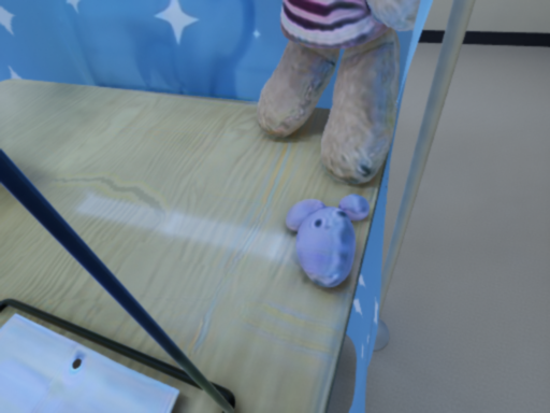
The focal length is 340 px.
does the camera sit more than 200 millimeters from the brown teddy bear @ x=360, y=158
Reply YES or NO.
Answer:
YES
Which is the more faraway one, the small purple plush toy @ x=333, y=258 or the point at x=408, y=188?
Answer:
the point at x=408, y=188
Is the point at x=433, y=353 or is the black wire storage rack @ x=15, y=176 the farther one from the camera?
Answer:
the point at x=433, y=353
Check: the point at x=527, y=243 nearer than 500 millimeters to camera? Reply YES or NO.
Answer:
NO
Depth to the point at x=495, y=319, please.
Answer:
971 millimeters
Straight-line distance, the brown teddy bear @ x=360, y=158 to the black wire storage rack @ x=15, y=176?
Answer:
277 millimeters
